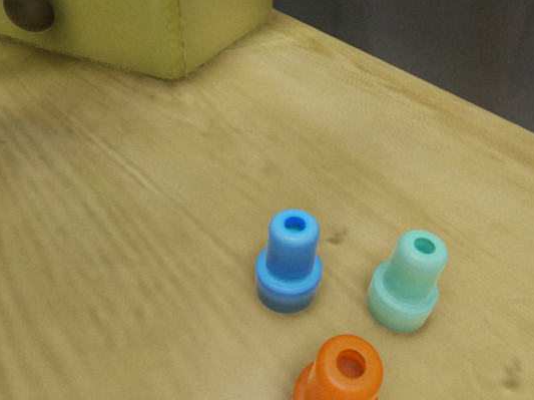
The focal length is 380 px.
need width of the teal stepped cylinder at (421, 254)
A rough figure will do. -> About 1 inch.
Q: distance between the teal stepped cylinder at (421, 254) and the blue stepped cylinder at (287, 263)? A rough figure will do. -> About 2 inches.
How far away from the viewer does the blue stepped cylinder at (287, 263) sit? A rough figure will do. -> About 5 inches.
